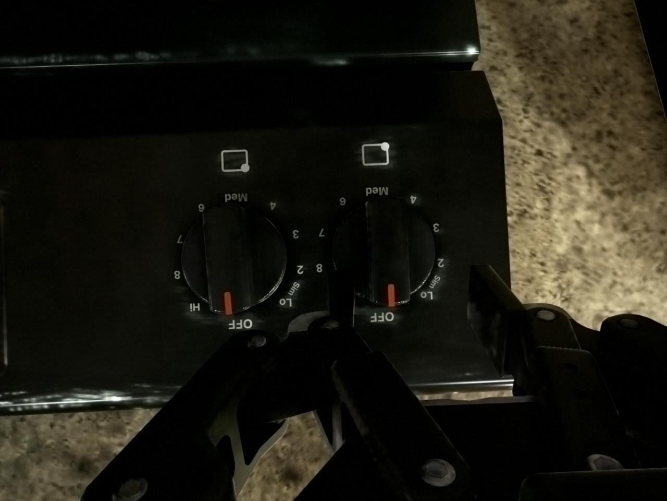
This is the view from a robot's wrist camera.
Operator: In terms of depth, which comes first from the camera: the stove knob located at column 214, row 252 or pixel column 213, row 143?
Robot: the stove knob located at column 214, row 252
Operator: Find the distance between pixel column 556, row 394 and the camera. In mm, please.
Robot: 89 millimetres
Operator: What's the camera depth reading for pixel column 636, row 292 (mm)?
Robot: 345 millimetres
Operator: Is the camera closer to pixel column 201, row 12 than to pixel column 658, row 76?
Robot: yes
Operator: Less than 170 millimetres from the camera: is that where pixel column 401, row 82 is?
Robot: no
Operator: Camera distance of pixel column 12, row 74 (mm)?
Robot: 289 millimetres
